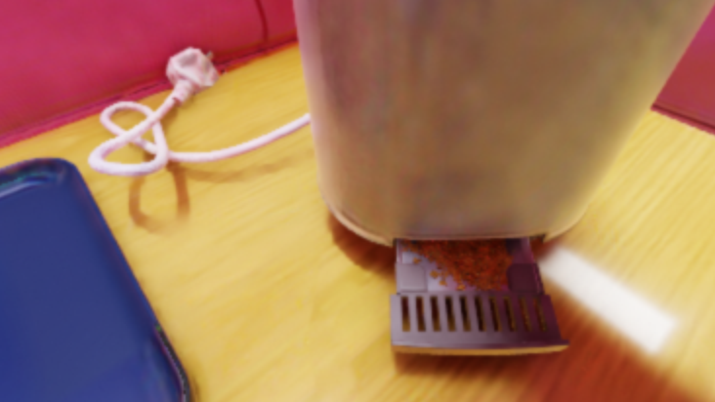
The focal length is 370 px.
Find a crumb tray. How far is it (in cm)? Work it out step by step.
Location: (444, 342)
Endpoints: (389, 297), (550, 295)
Size in pixels = √((550 - 389)² + (297 - 295)²) = 161 px
Real size ≈ 6.7 cm
Depth = focal length · real size / size in pixels = 370 · 6.7 / 161 = 15.4 cm
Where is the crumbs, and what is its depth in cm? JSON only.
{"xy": [487, 248], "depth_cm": 16.9}
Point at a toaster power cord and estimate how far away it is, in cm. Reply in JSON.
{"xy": [180, 157], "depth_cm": 22.7}
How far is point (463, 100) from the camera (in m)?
0.105
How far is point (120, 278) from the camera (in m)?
0.181
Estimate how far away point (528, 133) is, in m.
0.115
